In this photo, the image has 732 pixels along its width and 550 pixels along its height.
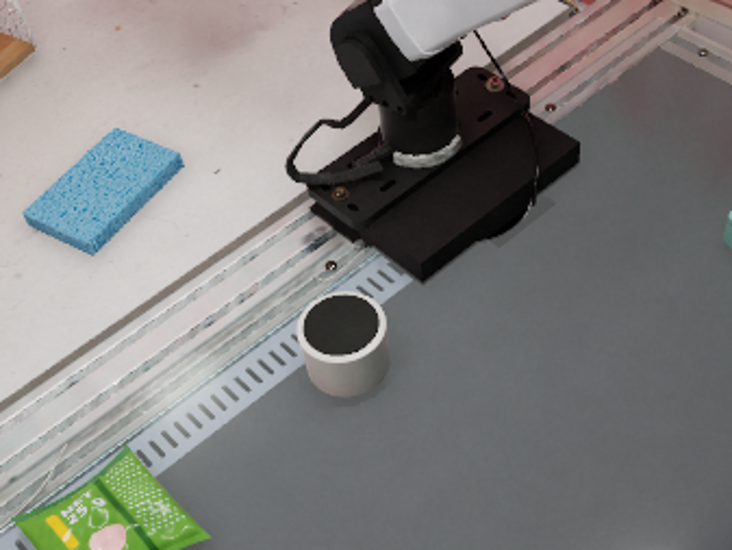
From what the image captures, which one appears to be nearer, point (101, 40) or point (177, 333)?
point (177, 333)

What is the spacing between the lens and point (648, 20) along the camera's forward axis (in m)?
0.997

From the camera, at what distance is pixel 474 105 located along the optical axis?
89.3 cm

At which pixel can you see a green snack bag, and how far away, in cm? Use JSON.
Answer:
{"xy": [83, 538], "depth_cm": 66.9}

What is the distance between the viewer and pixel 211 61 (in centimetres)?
101.9

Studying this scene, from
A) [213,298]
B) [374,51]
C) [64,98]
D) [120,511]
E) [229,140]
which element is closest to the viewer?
[120,511]

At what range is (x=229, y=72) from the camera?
1006 mm

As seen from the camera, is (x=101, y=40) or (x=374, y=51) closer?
(x=374, y=51)

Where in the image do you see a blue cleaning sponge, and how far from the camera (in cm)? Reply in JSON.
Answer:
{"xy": [144, 164], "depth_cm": 91.0}

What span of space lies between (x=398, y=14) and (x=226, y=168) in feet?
0.803

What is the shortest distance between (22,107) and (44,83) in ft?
0.118

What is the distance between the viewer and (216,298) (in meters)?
0.828

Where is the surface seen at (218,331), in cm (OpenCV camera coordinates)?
(-11.3, 4.3, 80.6)

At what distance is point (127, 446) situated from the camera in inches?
28.53

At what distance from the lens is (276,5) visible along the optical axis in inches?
42.06

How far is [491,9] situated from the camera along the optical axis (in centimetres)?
69.7

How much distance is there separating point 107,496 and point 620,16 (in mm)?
650

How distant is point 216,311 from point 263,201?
11.6 centimetres

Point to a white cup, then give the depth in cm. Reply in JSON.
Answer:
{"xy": [355, 344], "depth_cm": 71.5}

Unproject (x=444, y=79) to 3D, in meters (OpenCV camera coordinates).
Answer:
(0.061, -0.151, 0.823)
